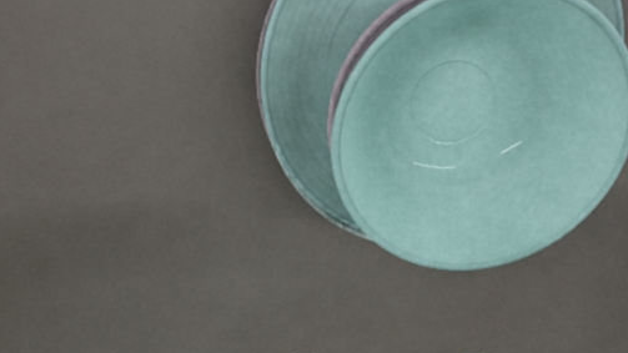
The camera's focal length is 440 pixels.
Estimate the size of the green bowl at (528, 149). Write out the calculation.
Physical size ≈ 13.4 cm
Opposite edges: (370, 238), (599, 10)
Size in pixels = √((599 − 370)² + (238 − 10)²) = 323 px
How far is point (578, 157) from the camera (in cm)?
22.2
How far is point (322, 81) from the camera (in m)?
0.250
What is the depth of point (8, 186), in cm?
28.3
